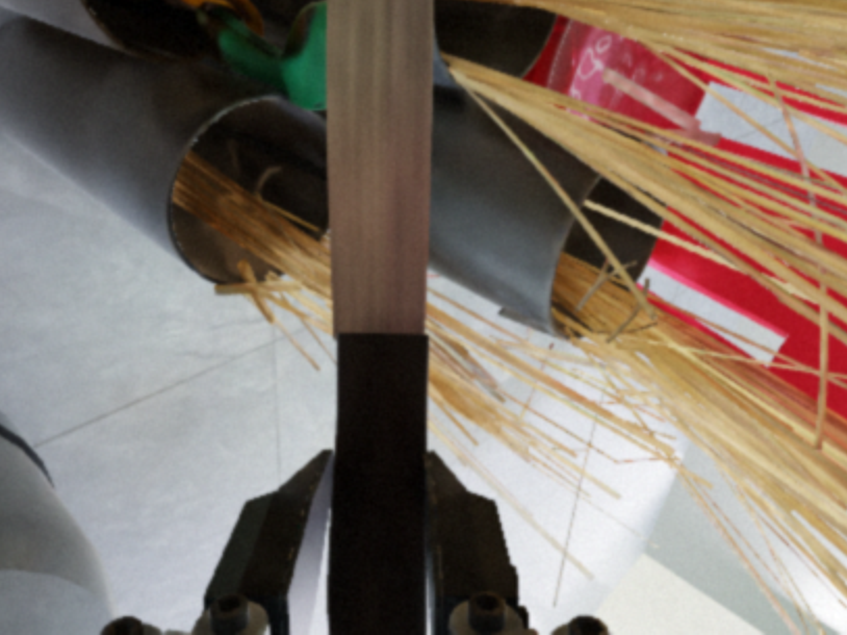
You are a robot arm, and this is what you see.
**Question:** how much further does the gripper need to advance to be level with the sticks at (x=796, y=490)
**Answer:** Roughly 10.5 centimeters

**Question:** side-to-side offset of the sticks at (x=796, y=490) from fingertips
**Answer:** 17.2 centimeters right

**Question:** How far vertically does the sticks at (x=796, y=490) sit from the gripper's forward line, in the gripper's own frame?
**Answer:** 7.0 centimeters down

